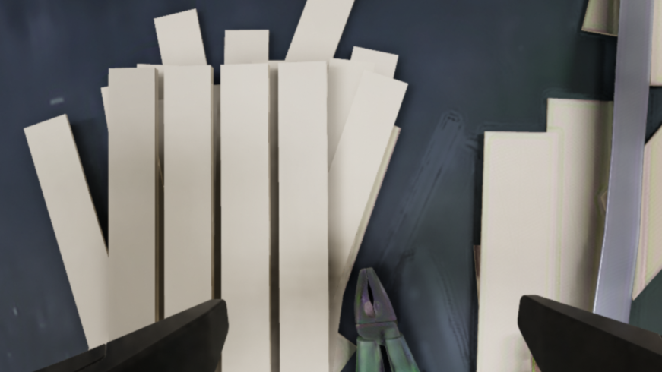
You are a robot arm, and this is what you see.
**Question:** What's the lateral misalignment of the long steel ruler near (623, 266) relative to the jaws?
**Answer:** Right by 14.1 centimeters

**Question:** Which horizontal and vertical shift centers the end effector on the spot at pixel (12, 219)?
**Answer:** Left by 21.7 centimeters, up by 0.1 centimeters

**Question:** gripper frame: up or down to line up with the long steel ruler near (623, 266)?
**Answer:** Down

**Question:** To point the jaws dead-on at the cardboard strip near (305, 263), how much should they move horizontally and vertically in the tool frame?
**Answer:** Left by 3.0 centimeters, down by 1.5 centimeters

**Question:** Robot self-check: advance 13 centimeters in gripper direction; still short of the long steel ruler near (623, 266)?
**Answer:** No

